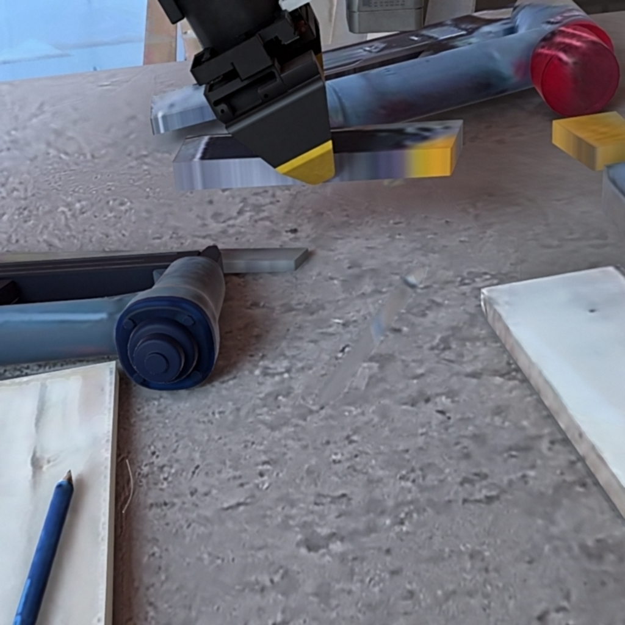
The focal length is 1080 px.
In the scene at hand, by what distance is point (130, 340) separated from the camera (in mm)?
569

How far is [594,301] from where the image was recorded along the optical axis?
0.60 m

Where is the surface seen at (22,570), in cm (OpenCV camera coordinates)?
(-12.2, 10.9, 45.5)

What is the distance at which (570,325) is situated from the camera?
0.58 metres

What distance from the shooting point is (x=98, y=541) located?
18.40 inches

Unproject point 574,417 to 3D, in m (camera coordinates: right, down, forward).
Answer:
(0.125, 0.050, 0.511)

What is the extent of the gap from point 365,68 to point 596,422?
55.3 cm

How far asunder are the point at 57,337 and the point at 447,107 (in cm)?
43.9

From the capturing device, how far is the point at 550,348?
56.5 cm

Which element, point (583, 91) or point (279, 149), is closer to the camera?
point (279, 149)

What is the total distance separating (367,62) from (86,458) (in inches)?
22.52

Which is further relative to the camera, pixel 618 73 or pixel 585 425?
pixel 618 73

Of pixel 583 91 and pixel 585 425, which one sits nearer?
pixel 585 425

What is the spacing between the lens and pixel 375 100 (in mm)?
865

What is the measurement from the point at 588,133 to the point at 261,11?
7.94 inches

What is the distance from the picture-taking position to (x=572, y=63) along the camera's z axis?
0.87m

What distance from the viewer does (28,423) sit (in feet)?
1.82
